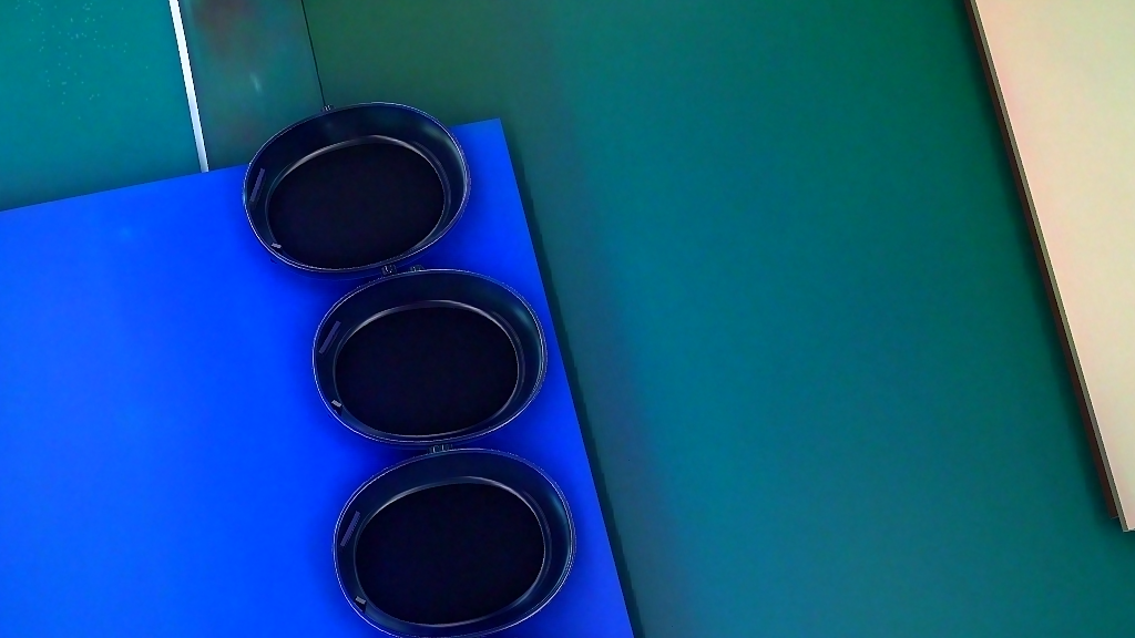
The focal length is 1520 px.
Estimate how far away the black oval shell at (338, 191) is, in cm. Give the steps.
Real span: about 9.7 cm
Opposite edges: (242, 200), (471, 181)
Span in pixels = sqrt((471 - 242)^2 + (200 - 181)^2) = 230 px
Depth = focal length * real span / span in pixels = 1520 * 9.7 / 230 = 64.1 cm
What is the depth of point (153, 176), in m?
0.690
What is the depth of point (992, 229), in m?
0.732
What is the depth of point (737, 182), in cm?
72.5
